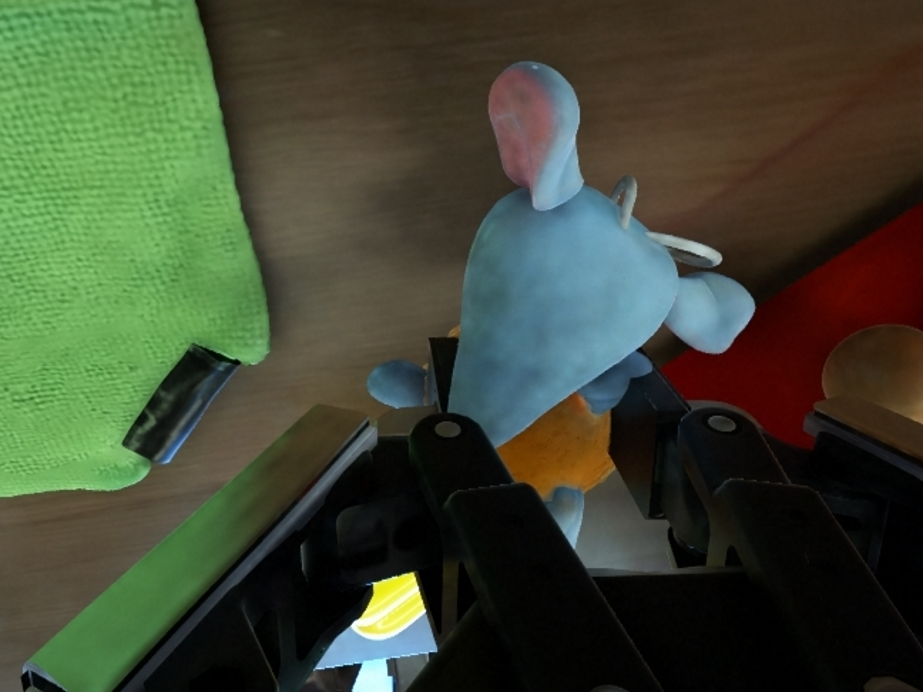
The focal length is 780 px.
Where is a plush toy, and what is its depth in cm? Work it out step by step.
Position in the image: (581, 272)
Edges: (450, 391), (636, 219)
Size in the image = sqrt((636 - 450)**2 + (391 - 219)**2) = 253 px
Real size ~ 4.4 cm
Distance = focal length * real size / size in the image = 780 * 4.4 / 253 = 13.6 cm
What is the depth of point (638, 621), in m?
0.088
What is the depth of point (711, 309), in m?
0.145
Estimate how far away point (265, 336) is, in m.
0.194
